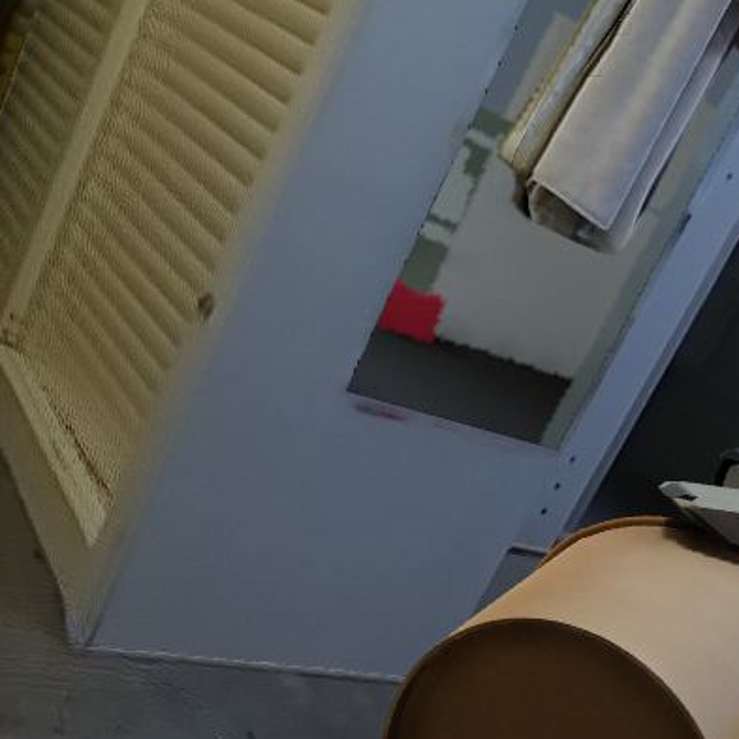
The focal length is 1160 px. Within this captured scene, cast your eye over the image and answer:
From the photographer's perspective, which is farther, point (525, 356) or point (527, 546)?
point (527, 546)

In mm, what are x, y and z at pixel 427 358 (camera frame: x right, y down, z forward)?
(78, -15, 1530)

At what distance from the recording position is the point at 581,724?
22.4 centimetres

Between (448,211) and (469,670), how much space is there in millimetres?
1239

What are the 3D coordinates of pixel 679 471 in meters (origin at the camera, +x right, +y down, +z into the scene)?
(0.529, 0.173, 1.947)

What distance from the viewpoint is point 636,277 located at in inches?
64.17

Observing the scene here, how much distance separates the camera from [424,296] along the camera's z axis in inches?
58.44

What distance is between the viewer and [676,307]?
1.773 metres

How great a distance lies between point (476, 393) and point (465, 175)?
1.041 ft

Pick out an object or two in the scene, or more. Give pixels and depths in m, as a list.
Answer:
- tan cup [651,698]: 0.217 m

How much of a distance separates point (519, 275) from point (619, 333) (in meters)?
0.217

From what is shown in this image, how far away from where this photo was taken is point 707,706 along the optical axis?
21.5 centimetres

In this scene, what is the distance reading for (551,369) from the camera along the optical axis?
1636mm

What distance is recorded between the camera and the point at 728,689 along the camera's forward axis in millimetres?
225

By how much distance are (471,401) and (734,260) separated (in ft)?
1.675

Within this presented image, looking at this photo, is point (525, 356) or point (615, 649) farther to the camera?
point (525, 356)

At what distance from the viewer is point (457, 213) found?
4.765 feet

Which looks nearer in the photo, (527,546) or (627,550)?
(627,550)
